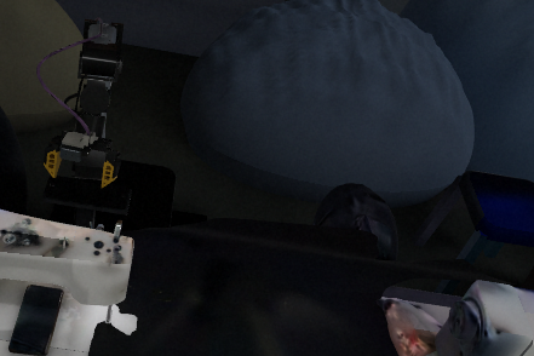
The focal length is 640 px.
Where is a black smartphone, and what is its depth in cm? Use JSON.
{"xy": [40, 310], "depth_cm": 132.7}
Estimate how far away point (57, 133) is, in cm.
290.1
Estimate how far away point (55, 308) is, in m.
1.337
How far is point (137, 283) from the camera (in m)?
1.418
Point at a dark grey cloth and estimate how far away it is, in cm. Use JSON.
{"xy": [290, 338], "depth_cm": 131.6}
